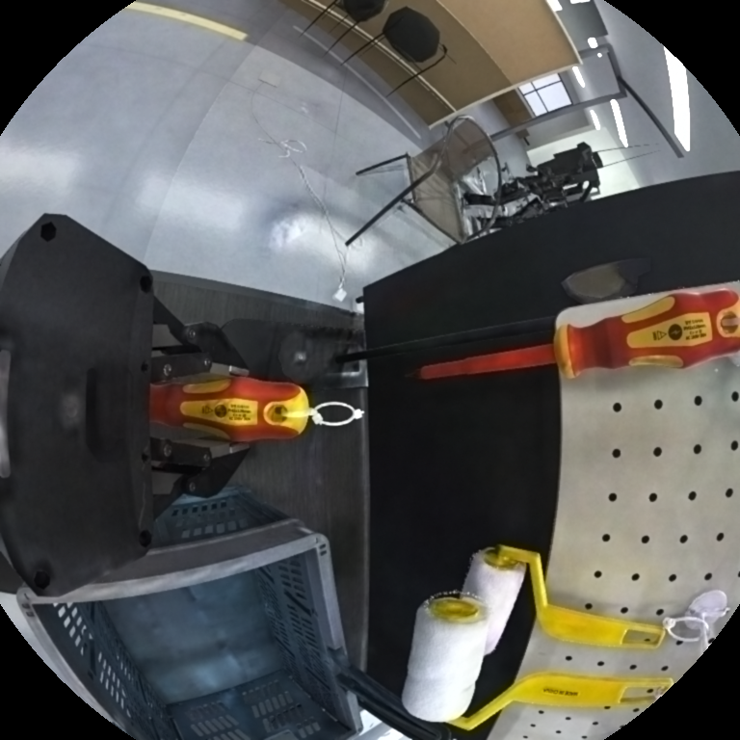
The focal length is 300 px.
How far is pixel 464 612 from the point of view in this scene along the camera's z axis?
119mm

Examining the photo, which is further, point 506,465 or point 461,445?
point 461,445

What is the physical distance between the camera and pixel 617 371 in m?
0.145

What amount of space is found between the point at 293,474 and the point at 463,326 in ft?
0.814

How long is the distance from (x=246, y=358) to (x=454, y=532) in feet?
0.955

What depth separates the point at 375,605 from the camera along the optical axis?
359 millimetres

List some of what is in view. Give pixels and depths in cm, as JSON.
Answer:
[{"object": "blue grey basket", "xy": [189, 593], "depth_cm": 21.0}, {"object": "paint roller", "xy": [458, 622], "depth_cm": 10.7}]

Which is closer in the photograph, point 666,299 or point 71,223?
point 71,223

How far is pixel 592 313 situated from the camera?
15.9 cm

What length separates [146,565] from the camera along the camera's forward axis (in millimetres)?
106

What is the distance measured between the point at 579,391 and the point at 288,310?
0.302 meters

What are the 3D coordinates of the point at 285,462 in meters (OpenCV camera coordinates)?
(-0.094, 0.104, 0.318)

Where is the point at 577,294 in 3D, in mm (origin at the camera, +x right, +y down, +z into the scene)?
(177, -65, 210)

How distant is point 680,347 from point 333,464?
35.8 centimetres

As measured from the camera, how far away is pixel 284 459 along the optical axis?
0.318 meters

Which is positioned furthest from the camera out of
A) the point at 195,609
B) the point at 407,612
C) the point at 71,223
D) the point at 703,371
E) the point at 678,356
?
the point at 407,612

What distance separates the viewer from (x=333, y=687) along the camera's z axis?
16.9 cm

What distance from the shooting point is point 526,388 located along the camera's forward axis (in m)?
0.248
